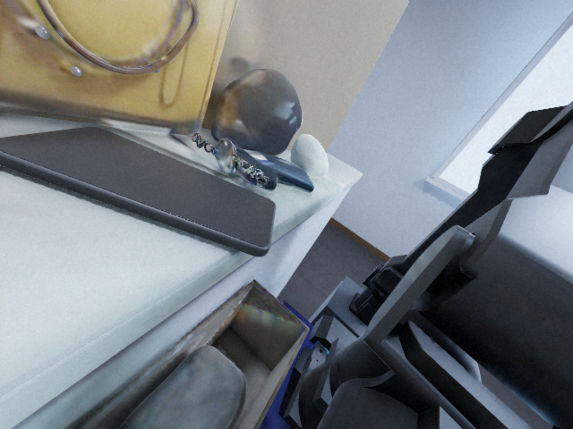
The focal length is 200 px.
### Estimate how far from the lens the key chain near (223, 153) is. Give it in inches. No need to be exact. Format: JSON
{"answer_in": 8}

### From the camera, how far is the dark grey rectangular slab near (148, 183)? Give it in inches. No need to be exact. Format: JSON
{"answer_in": 5}

### How far away from the viewer does pixel (353, 283) sit? Give it in inches. No need to be exact. Format: JSON
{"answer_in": 20}

### whats closer to the camera pixel (82, 288) or pixel (231, 416)
Format: JSON
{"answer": "pixel (82, 288)"}

### Hey, which is nearer the camera, pixel (430, 236) or pixel (40, 219)? Format: JSON
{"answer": "pixel (40, 219)"}

### Is the gap between the camera and pixel (320, 247) smaller than 200in? Format: JSON
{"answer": true}

### Can you tell how far pixel (196, 183) is from the camera? Give it in inches. No need to be exact. Format: JSON
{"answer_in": 6}

